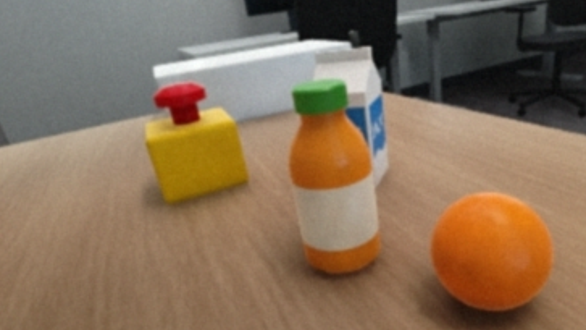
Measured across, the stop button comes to 7 centimeters.
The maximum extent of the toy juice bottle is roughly 10 centimeters.
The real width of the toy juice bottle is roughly 4 centimeters.
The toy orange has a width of 5 centimeters.
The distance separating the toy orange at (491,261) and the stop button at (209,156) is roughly 24 centimeters.
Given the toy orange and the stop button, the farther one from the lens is the stop button.
